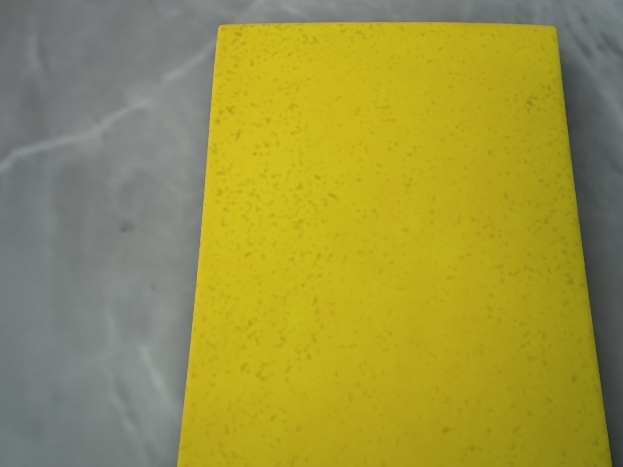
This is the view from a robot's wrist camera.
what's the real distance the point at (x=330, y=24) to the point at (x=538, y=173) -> 2.0 in.
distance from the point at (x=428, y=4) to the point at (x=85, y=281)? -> 3.8 in.
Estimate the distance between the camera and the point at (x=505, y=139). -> 4.7 in.
